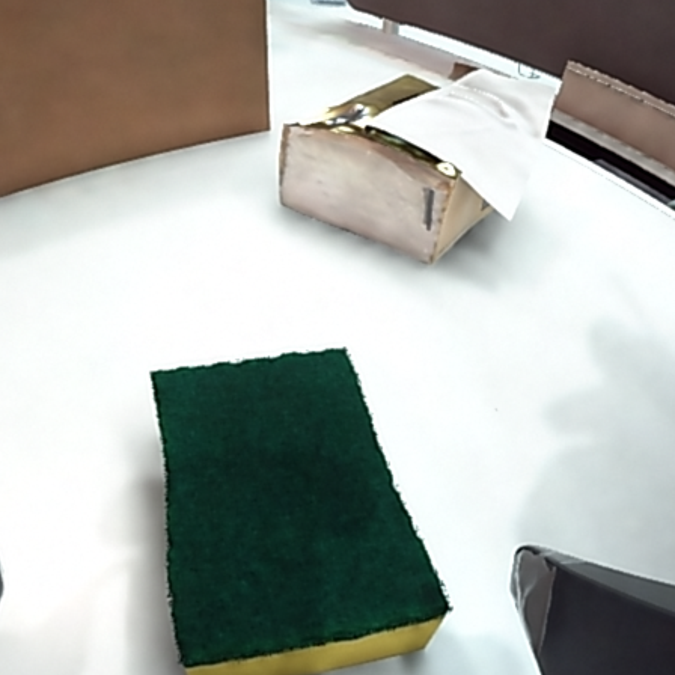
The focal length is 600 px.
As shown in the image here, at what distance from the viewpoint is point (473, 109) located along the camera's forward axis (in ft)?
1.024

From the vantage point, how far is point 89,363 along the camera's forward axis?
0.765 feet

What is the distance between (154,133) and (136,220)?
9.5cm

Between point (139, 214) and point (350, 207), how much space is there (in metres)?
0.122

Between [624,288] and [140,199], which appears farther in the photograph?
[140,199]

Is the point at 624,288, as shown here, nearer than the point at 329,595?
No

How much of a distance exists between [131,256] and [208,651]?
0.221 metres

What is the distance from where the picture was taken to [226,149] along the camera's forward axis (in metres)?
0.403

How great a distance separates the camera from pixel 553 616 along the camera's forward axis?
0.250 feet

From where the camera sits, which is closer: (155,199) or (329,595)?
(329,595)

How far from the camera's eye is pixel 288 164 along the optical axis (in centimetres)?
32.1

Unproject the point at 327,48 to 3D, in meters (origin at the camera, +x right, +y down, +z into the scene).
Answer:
(-0.005, -0.343, 0.654)

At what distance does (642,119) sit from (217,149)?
37.6cm

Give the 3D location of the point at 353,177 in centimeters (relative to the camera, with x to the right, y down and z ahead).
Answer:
(0.9, -8.4, 30.5)

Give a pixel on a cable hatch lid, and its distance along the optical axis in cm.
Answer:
(653,125), 46.7 cm

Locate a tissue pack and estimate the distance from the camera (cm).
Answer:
[335,163], 30.6 cm

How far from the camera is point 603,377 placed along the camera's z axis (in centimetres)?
25.1

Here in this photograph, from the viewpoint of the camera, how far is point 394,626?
133mm

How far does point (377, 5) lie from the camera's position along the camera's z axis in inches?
29.27
